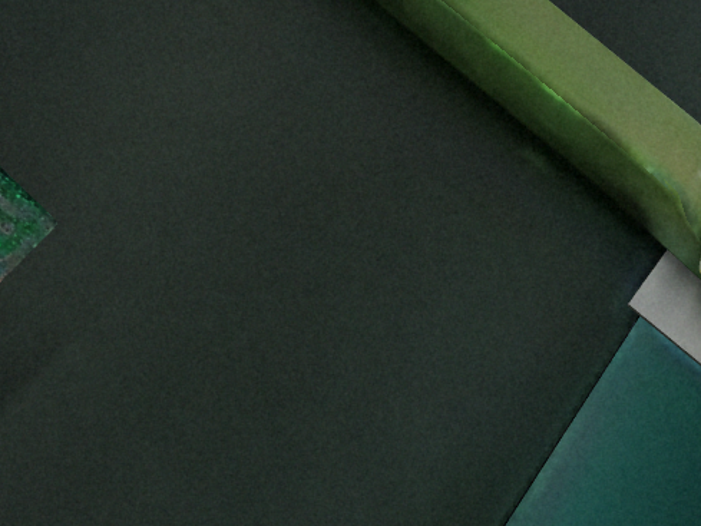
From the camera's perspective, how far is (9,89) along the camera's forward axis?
63.1 cm

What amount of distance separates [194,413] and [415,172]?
19.5cm

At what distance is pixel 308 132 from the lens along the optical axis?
2.259 ft

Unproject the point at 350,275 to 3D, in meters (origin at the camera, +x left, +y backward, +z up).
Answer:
(0.000, -0.652, -0.006)

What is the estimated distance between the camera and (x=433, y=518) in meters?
0.60

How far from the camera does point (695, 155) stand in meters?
0.72

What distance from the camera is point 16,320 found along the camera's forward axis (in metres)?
0.57

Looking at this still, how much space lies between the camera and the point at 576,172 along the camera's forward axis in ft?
2.44

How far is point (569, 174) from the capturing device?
2.437 ft

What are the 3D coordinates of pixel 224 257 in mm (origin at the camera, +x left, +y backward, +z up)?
(60, -630, 3)

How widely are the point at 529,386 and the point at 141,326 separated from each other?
19.7 centimetres

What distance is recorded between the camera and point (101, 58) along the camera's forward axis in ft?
2.17

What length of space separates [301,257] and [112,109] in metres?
0.12

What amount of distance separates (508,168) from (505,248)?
2.08 inches

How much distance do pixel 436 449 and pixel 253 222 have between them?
141 millimetres

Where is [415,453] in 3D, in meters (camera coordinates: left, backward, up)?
(-0.030, -0.615, -0.088)

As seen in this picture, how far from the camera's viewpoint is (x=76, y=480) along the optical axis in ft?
1.79
